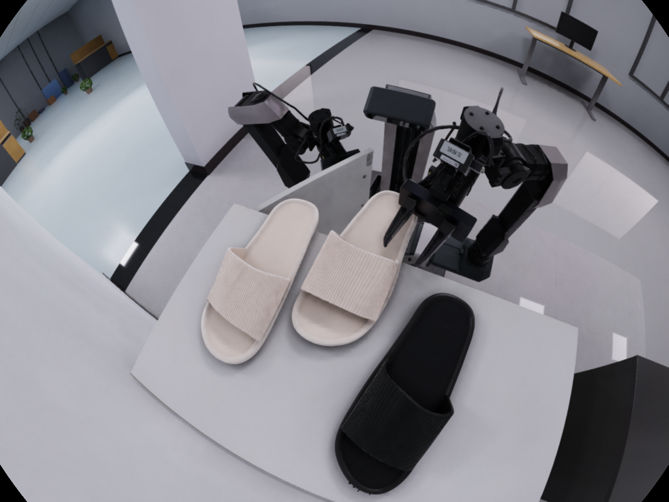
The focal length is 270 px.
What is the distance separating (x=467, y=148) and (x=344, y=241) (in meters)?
0.177

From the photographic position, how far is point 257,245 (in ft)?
1.237

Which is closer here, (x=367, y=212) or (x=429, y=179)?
(x=429, y=179)

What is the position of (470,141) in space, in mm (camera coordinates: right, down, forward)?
(168, -136, 292)

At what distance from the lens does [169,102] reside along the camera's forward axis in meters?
1.225

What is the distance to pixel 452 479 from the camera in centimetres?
22.0

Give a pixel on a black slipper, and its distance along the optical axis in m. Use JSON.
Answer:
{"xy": [383, 435], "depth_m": 0.217}

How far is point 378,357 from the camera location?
30.4cm

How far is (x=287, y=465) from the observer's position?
24.2 centimetres

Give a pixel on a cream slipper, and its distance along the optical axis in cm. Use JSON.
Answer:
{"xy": [333, 316], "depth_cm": 32.2}

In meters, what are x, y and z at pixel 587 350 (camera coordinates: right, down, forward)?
(1.453, 0.568, 1.015)

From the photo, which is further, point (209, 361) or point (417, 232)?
point (417, 232)

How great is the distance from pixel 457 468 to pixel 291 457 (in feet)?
0.639

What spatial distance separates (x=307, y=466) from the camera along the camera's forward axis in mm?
241

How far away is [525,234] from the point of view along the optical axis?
141.2 cm

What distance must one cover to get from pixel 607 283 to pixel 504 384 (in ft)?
6.189

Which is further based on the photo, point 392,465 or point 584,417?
point 584,417

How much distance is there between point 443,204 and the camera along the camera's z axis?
1.055 ft

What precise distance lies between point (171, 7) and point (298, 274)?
162.5cm
